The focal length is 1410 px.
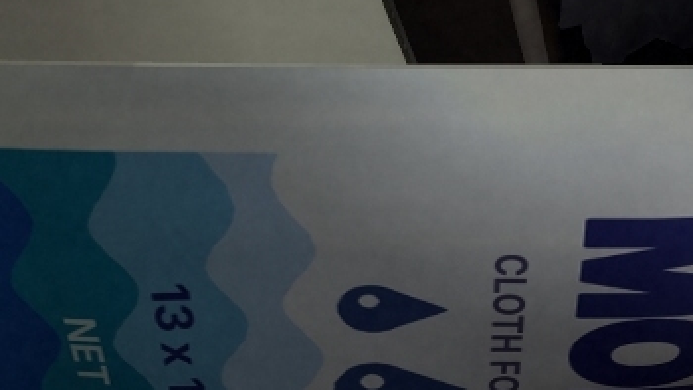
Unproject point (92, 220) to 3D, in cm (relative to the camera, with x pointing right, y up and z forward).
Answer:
(-1.4, -0.1, 7.6)

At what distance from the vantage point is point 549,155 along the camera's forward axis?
0.07 meters

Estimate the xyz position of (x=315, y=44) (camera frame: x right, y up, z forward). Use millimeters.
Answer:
(-4, 19, 182)

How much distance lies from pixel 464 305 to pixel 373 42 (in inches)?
4.25

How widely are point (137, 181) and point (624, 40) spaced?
0.41m

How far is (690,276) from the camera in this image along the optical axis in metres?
0.08

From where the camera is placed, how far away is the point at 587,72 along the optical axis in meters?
0.07

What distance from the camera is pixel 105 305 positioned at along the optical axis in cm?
8.0

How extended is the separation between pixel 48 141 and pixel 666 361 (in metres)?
0.04

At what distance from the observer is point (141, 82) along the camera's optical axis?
7.1 centimetres

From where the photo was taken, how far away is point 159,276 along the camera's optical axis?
0.258 feet

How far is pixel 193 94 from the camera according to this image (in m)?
0.07

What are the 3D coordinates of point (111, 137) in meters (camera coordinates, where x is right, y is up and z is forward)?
(-0.012, 0.003, 0.073)

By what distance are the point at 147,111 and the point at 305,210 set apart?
10 millimetres

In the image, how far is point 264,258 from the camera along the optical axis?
78mm

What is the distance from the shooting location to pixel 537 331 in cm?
8.2
